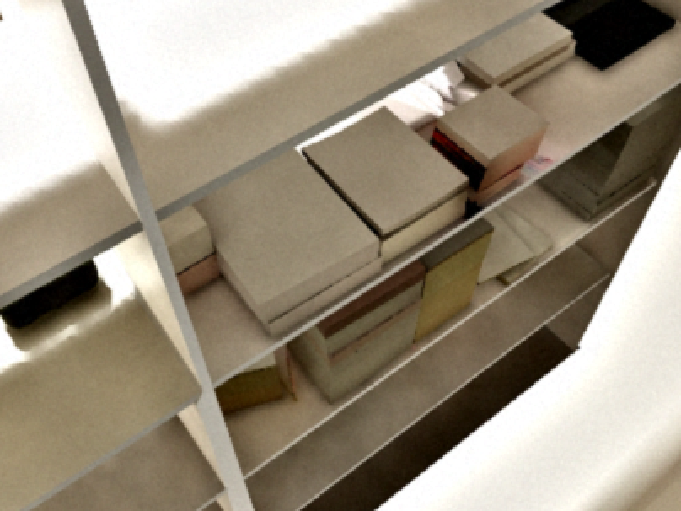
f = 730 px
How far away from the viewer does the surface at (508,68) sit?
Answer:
135.4 centimeters
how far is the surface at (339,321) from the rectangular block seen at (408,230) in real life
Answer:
20.1 centimeters
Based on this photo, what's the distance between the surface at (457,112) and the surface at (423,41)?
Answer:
36.8 centimeters
